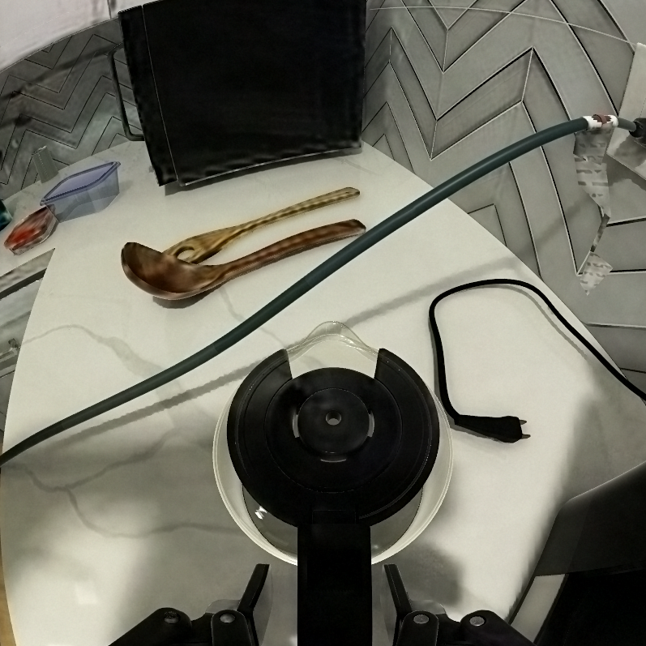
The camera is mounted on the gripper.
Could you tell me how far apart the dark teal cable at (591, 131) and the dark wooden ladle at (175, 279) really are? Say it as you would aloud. thirty-nine centimetres
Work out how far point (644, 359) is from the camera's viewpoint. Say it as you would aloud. twenty-two centimetres
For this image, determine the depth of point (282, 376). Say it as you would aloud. sixteen centimetres
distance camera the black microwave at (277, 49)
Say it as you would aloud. thirty-nine centimetres
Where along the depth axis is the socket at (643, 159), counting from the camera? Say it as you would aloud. seventeen centimetres
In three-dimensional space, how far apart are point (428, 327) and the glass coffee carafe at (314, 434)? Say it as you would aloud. twenty centimetres
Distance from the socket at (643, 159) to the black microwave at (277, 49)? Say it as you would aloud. forty-nine centimetres
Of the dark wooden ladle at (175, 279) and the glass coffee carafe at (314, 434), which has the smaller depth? the glass coffee carafe
